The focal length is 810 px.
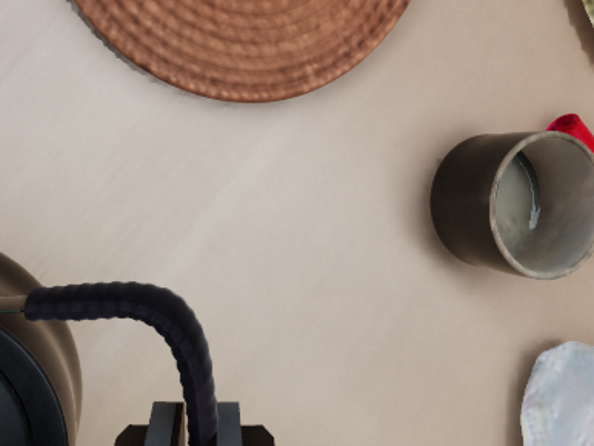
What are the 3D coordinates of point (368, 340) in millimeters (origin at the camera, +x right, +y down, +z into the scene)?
(29, 49, 342)

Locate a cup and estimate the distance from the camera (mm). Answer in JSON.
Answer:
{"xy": [554, 185], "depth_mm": 355}

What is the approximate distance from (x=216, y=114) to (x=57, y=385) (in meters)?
0.145

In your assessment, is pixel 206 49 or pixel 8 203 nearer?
pixel 8 203

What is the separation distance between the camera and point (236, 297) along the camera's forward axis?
314mm

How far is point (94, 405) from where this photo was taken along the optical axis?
292 mm

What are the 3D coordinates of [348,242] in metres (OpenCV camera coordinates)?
(0.021, 0.008, 0.334)

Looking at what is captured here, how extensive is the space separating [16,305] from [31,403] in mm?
33

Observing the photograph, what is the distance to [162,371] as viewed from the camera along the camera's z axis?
0.993 feet

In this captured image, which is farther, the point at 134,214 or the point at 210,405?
the point at 134,214

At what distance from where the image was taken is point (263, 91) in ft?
0.998

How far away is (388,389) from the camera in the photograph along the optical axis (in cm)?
34.8

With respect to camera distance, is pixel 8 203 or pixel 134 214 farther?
pixel 134 214

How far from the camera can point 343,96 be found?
32.8 cm

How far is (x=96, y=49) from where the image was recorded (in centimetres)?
28.2

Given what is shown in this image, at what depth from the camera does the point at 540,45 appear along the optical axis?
1.213 ft

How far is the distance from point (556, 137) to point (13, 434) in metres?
0.231

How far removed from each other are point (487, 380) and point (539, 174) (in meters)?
0.093
